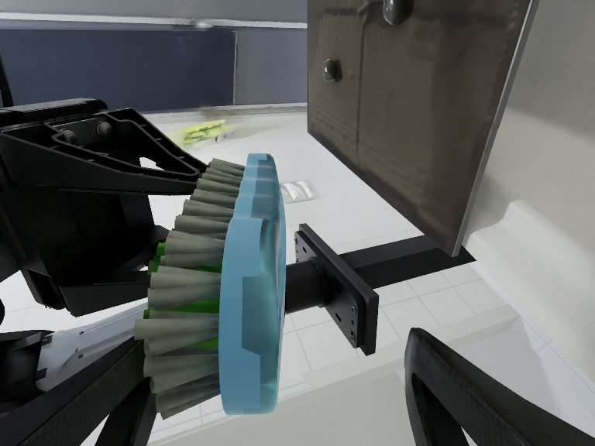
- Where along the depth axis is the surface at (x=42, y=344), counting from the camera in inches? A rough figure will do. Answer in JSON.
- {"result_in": 14}
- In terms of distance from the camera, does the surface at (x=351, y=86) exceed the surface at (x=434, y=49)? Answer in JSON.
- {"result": true}
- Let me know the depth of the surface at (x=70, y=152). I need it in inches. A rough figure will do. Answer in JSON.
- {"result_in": 5}
